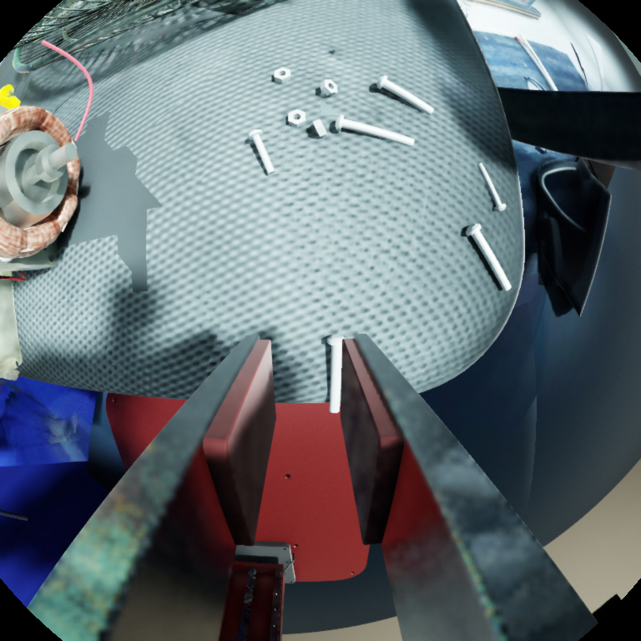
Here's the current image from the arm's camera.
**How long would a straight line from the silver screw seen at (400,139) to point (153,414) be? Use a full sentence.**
Going straight from the silver screw seen at (400,139) to point (153,414) covers 21.2 in.

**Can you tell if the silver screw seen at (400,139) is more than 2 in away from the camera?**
yes

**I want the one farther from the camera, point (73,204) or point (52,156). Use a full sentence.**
Of point (73,204) and point (52,156), the one farther from the camera is point (73,204).

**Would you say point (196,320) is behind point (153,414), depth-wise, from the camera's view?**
no

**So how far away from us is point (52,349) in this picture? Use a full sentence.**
Point (52,349) is at a depth of 4.6 in.

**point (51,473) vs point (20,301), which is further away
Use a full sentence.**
Between point (51,473) and point (20,301), the one lying at greater depth is point (51,473).

